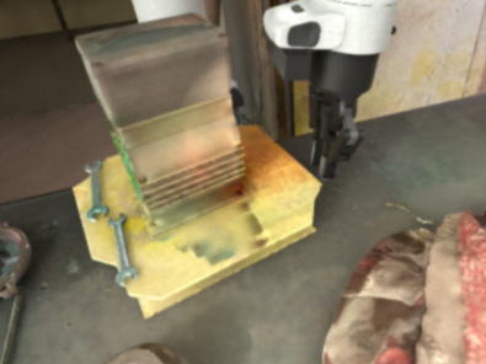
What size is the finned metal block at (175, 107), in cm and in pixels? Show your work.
Actual span ≈ 20.5 cm
Edges: (145, 22), (213, 211)
Apparent span = √((213 - 145)² + (211 - 22)²) = 201 px
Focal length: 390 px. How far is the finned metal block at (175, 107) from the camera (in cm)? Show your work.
Depth = focal length · actual span / apparent span = 390 · 20.5 / 201 = 39.8 cm
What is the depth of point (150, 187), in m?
0.372
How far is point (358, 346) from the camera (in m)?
0.307
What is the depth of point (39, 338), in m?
0.381
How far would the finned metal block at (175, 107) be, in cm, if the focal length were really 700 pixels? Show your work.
Depth = focal length · actual span / apparent span = 700 · 20.5 / 201 = 71.4 cm
